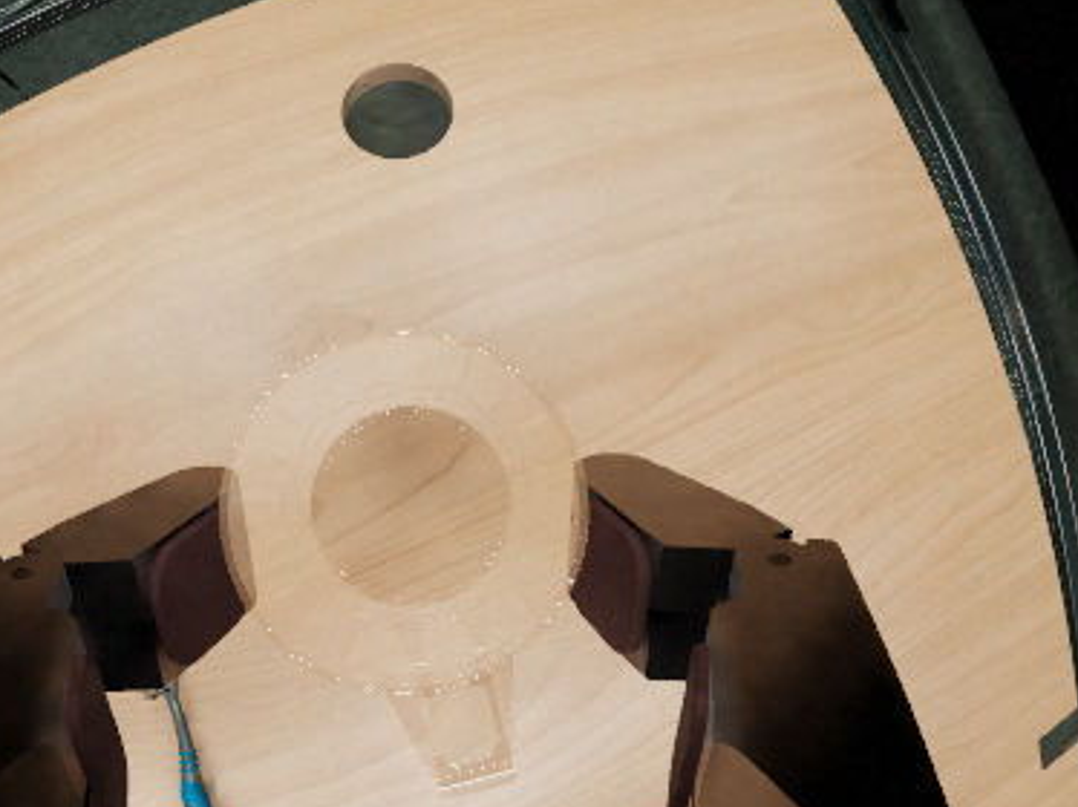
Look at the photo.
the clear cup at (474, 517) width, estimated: 75 mm.
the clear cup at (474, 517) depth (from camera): 252 mm.
